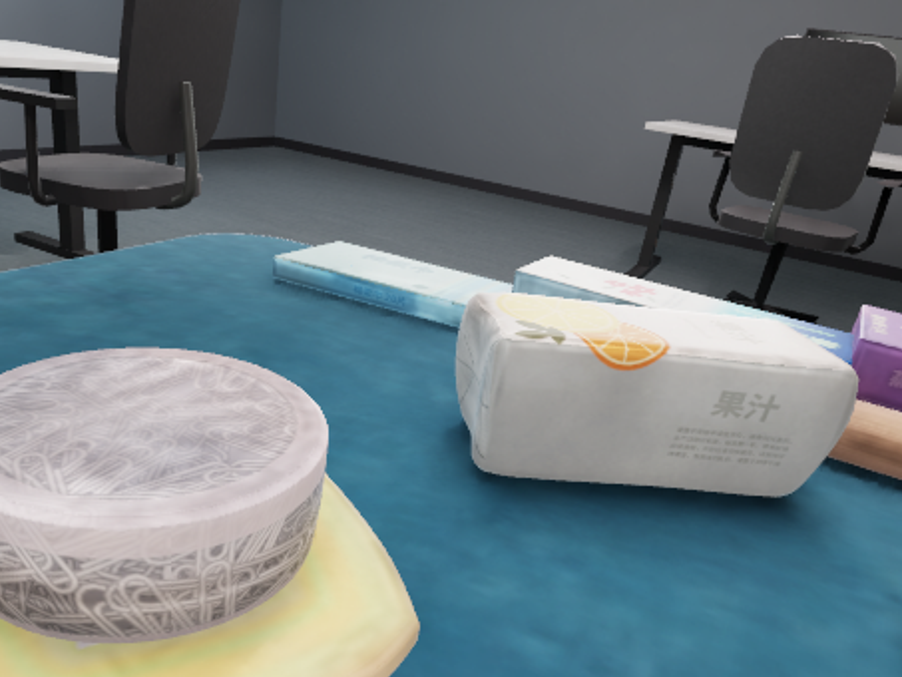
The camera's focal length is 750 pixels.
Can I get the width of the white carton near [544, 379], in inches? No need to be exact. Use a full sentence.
The real width of the white carton near [544, 379] is roughly 3 inches.
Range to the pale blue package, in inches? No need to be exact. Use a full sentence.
The range from the camera to the pale blue package is 17 inches.
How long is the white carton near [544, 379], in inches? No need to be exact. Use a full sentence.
Measured along its longest side, the white carton near [544, 379] is about 5 inches.
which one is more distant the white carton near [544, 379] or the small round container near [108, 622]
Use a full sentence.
Between the white carton near [544, 379] and the small round container near [108, 622], the more distant from the lens is the white carton.
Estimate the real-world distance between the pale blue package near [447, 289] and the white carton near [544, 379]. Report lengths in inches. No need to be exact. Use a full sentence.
The vector from the pale blue package near [447, 289] to the white carton near [544, 379] has a length of 7 inches.
